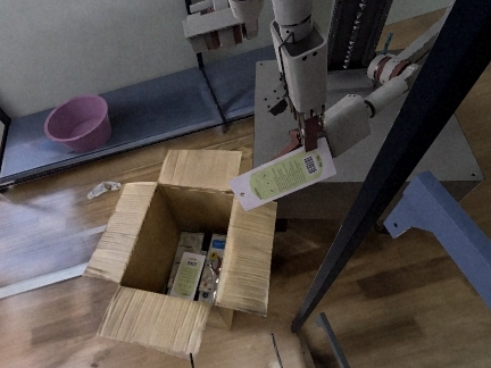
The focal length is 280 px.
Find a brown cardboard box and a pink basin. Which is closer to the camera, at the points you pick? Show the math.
Brown cardboard box: at (129, 259), depth ≈ 71.9 cm
Pink basin: at (76, 119), depth ≈ 145.3 cm
Comparison: 71.9 < 145.3
Closer: brown cardboard box
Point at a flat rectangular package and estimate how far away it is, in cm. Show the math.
Pixel: (284, 175)
Edge pixels: (237, 197), (330, 155)
Size in the image = √((330 − 237)² + (197 − 155)²) = 102 px
Physical size ≈ 18.3 cm
Depth = focal length × physical size ÷ size in the image = 280 × 18.3 ÷ 102 = 50.2 cm
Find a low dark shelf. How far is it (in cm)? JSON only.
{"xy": [189, 93], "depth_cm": 148.2}
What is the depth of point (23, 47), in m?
1.330
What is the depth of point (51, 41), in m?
1.339
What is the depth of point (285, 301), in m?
0.988
